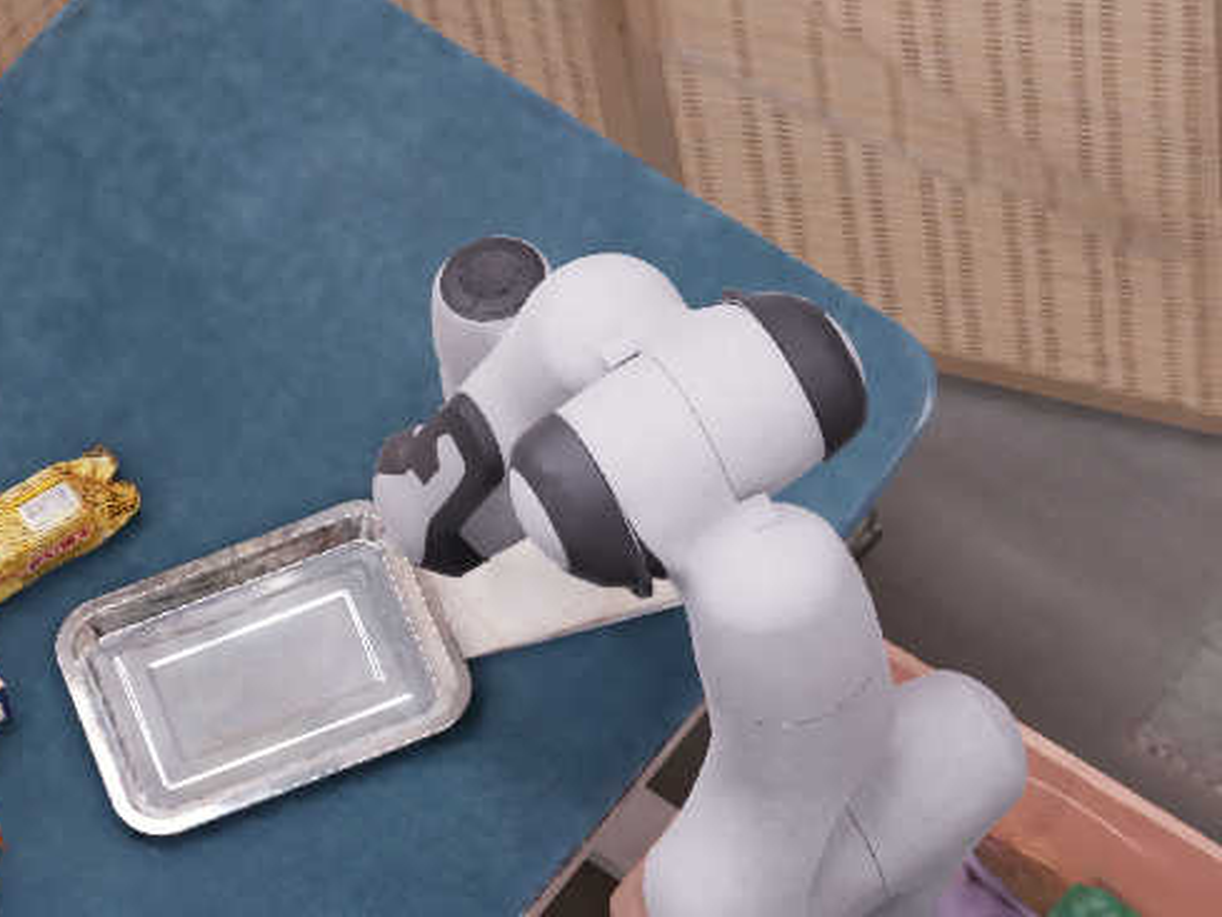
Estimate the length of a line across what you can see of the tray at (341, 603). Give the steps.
True size ~ 25.9 cm
Edges: (85, 736), (439, 599)
Apparent size = sqrt((439 - 85)**2 + (736 - 599)**2) = 380 px
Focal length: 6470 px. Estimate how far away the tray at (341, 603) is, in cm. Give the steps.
Distance = focal length * true size / apparent size = 6470 * 25.9 / 380 = 441.0 cm
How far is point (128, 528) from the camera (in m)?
4.49
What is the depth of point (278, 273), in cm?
456.8
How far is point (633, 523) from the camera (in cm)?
372.4
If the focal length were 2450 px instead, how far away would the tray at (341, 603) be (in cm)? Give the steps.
Distance = focal length * true size / apparent size = 2450 * 25.9 / 380 = 167.0 cm
